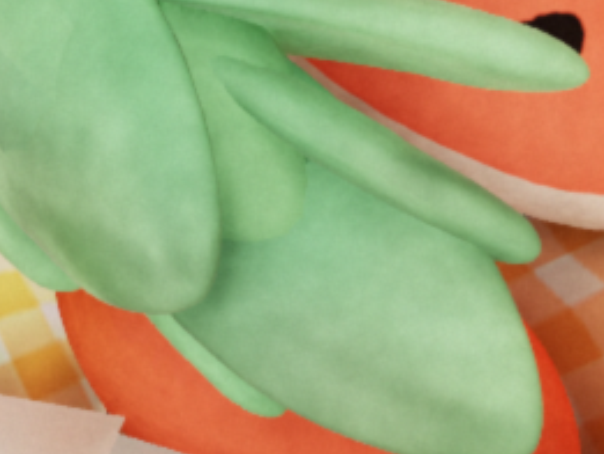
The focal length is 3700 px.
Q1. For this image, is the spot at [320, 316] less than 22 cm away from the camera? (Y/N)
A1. N.

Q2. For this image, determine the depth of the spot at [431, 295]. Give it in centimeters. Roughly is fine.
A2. Roughly 34 cm.

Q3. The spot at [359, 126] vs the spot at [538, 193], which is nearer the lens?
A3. The spot at [359, 126].

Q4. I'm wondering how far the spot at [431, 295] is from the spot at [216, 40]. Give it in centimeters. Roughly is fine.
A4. Roughly 3 cm.

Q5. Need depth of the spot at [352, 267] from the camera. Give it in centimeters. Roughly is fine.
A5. Roughly 34 cm.

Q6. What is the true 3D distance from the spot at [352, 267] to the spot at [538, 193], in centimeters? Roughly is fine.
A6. Roughly 7 cm.

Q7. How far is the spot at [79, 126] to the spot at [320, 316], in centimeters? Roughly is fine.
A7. Roughly 3 cm.

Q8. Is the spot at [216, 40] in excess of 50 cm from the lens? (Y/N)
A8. N.

